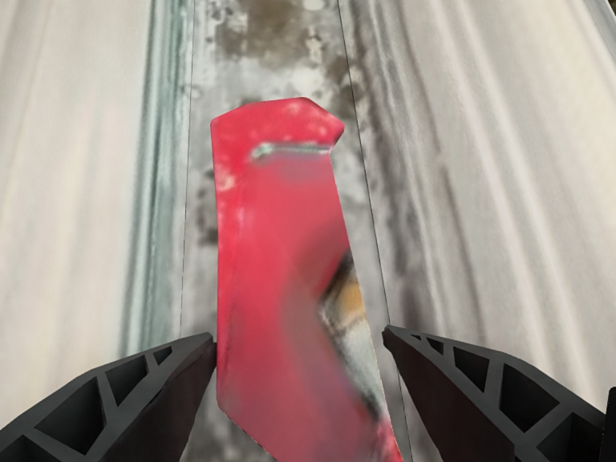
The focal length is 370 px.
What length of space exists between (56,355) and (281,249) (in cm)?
8.9

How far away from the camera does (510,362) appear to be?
84 millimetres

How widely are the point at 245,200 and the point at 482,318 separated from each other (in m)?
0.102

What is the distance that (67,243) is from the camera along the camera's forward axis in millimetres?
146

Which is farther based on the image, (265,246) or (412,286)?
(412,286)

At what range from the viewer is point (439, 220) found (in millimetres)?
161

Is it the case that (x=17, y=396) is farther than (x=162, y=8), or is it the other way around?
(x=162, y=8)

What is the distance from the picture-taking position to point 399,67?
19.1 cm

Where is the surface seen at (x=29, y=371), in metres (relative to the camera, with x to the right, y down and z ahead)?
(-0.096, 0.049, 0.127)

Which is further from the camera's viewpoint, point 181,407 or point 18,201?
point 18,201

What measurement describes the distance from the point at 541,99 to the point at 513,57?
26mm

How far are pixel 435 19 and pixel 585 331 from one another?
0.158 metres

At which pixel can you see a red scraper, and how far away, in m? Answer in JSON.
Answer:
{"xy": [308, 405], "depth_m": 0.111}

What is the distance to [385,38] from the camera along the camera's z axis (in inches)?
7.75

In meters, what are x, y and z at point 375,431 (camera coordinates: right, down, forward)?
(0.020, 0.060, 0.111)

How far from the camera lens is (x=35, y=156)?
15.4 cm

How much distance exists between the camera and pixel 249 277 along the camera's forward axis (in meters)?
0.124

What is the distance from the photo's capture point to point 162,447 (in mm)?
75
